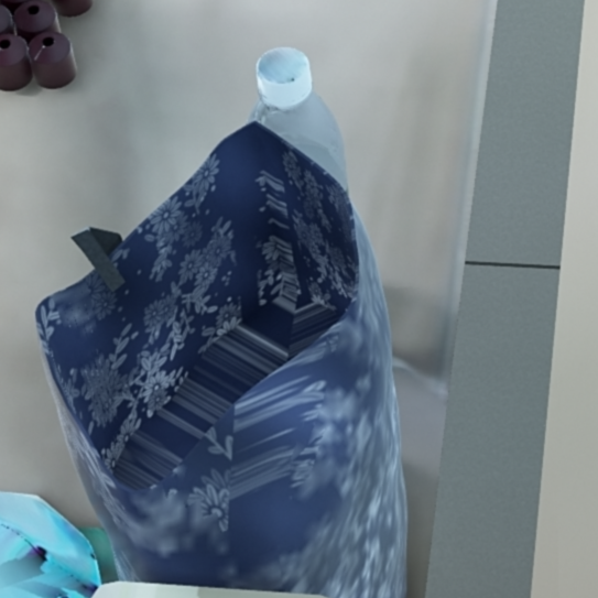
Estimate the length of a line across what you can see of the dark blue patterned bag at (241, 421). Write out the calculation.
Physical span ≈ 17.8 cm
Edge pixels: (71, 460), (394, 387)
Span in the image = sqrt((394 - 71)^2 + (460 - 387)^2) = 331 px
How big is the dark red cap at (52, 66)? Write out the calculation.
Physical span ≈ 3.9 cm
Edge pixels: (45, 32), (58, 88)
Span in the image = sqrt((58 - 45)^2 + (88 - 32)^2) = 57 px
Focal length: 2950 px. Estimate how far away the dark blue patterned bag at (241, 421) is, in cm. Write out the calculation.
Depth = focal length * physical span / span in the image = 2950 * 17.8 / 331 = 158.6 cm
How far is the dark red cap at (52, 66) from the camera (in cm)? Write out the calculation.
Depth = focal length * physical span / span in the image = 2950 * 3.9 / 57 = 201.8 cm
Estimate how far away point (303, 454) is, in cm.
150.6
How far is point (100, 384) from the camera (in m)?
1.611
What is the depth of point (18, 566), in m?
1.724
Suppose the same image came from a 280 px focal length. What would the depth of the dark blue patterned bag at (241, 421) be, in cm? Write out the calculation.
Depth = focal length * physical span / span in the image = 280 * 17.8 / 331 = 15.1 cm
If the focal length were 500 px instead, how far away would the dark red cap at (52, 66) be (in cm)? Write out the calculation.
Depth = focal length * physical span / span in the image = 500 * 3.9 / 57 = 34.2 cm
